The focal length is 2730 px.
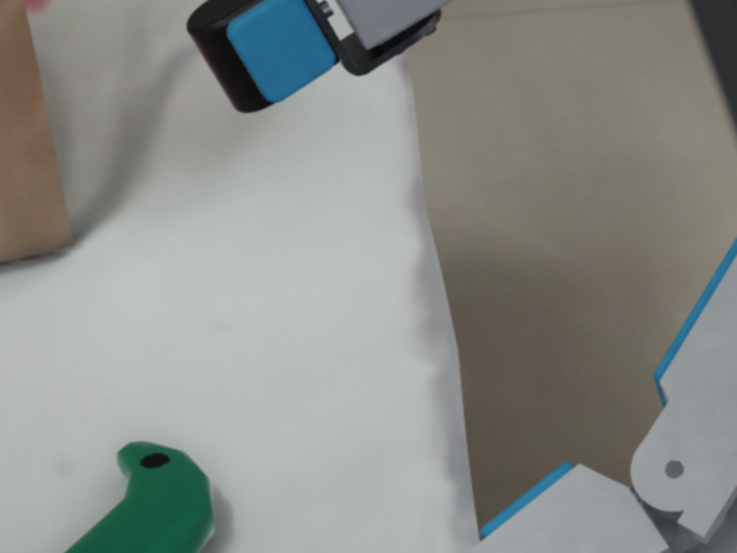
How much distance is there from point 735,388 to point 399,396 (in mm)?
471

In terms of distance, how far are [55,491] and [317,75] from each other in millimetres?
296

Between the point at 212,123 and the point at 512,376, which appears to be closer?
the point at 212,123

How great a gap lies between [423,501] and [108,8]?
0.385 metres

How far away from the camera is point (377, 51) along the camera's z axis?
2.009 feet

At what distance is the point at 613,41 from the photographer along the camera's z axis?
2.132 meters

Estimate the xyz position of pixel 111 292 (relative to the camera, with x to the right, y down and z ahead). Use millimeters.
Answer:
(-90, 6, 963)

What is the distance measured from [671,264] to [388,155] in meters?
0.835

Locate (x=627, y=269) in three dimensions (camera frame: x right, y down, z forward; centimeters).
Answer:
(17.5, -0.5, 184.2)

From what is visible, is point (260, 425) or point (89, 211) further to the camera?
point (89, 211)

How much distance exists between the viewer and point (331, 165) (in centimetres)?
103.0

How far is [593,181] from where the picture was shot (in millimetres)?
1947

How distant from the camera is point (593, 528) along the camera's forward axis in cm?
42.5

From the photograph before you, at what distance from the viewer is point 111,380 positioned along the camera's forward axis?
3.001 feet

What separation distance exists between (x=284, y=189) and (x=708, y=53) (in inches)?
44.70

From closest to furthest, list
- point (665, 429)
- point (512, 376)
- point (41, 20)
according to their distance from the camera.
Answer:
point (665, 429) → point (41, 20) → point (512, 376)

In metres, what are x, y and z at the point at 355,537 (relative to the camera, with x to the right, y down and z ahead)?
(-0.004, 0.080, 0.832)

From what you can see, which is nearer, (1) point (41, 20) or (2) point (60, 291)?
(2) point (60, 291)

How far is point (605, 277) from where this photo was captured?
72.26 inches

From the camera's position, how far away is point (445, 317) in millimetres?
934

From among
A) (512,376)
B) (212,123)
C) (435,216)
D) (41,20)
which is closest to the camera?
(212,123)

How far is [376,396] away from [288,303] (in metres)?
0.068

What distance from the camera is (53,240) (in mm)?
984
